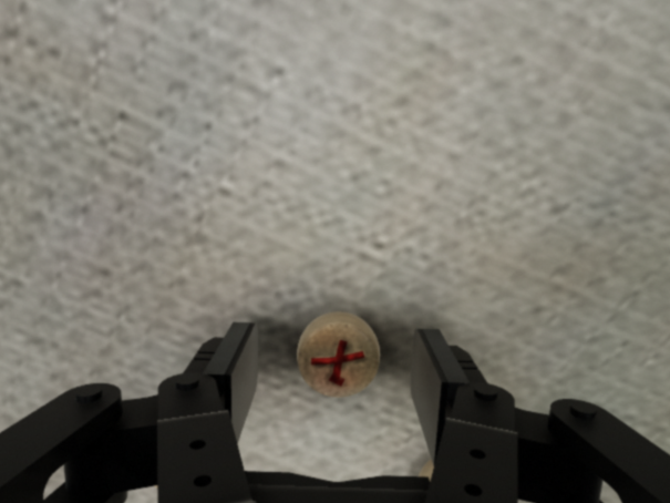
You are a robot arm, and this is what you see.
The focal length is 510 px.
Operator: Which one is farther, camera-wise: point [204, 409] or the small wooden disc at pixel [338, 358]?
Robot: The small wooden disc at pixel [338, 358] is further.
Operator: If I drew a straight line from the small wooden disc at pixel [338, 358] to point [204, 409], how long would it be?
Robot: It's about 5.8 cm.
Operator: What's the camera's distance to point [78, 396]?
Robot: The depth is 10.0 cm.
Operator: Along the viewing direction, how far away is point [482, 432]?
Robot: I'd estimate 8.6 cm.
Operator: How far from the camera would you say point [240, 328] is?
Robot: The camera is 14.4 cm from point [240, 328].
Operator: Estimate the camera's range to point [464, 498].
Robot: That's 7.0 cm.
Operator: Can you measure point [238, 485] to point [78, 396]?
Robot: Around 4.7 cm, point to point.
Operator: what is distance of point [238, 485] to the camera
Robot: I'd say 7.1 cm.
